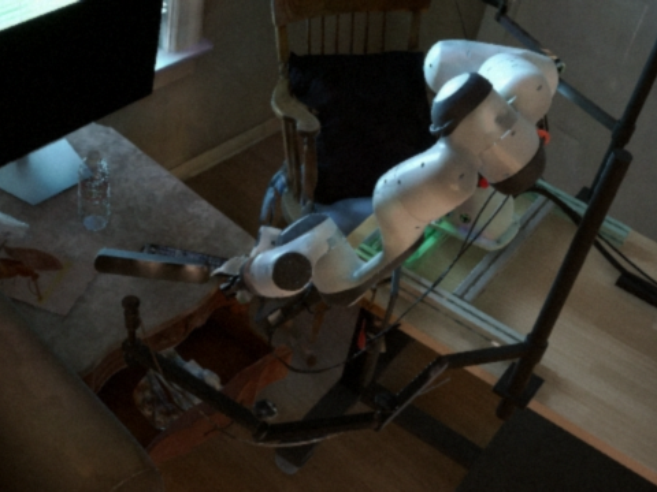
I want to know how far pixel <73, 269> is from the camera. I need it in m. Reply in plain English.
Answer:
Seen from the camera, pixel <73, 269> lies at a depth of 2.21 metres.
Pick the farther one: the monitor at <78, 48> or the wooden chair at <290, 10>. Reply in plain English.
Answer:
From the camera's viewpoint, the farther of the monitor at <78, 48> and the wooden chair at <290, 10> is the wooden chair.
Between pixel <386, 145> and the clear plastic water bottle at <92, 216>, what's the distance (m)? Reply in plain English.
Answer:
A straight line from pixel <386, 145> to the clear plastic water bottle at <92, 216> would be 0.79 metres long.
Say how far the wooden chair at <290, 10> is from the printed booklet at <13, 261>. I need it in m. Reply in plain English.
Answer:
The distance from the wooden chair at <290, 10> to the printed booklet at <13, 261> is 0.94 metres.
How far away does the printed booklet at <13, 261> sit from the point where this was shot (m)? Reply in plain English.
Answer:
Relative to the camera, the printed booklet at <13, 261> sits at a depth of 2.20 metres.
